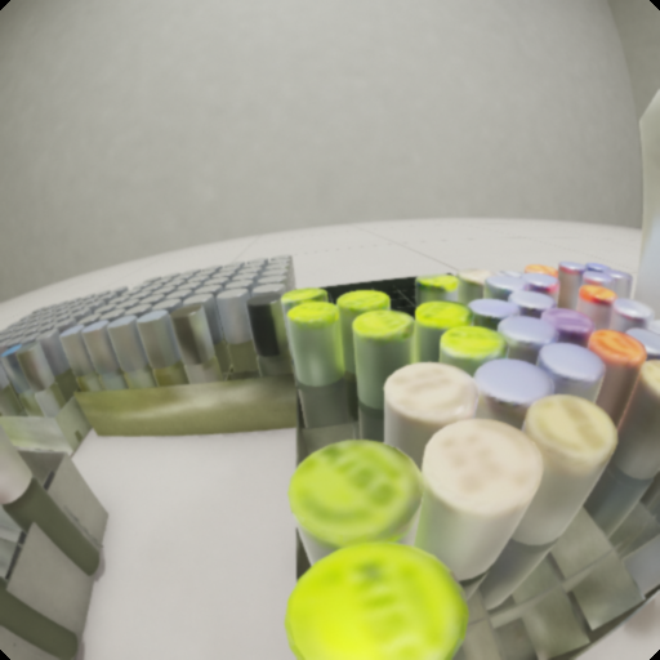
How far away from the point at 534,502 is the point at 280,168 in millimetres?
1551

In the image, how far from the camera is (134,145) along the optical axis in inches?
47.17

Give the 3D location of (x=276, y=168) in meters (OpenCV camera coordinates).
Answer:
(-0.252, -0.763, 1.345)

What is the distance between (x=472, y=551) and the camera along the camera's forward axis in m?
0.038

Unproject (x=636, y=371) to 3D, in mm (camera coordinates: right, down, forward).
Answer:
(82, 11, 56)

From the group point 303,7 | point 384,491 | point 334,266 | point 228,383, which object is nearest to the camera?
point 384,491

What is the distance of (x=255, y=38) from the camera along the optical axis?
1.053 m

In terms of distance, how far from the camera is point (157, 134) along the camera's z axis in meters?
1.199

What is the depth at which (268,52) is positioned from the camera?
1097 mm

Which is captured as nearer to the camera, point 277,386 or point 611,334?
point 611,334

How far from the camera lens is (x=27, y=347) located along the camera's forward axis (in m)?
0.132

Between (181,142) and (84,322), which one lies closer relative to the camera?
(84,322)

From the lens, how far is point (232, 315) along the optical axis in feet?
0.544

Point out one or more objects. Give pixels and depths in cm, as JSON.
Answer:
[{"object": "vial", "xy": [330, 508], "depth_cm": 3.7}]

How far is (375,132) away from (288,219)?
61.5cm

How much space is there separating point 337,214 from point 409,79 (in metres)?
0.829

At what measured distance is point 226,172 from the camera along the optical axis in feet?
4.348

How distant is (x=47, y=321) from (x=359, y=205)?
145.0 cm
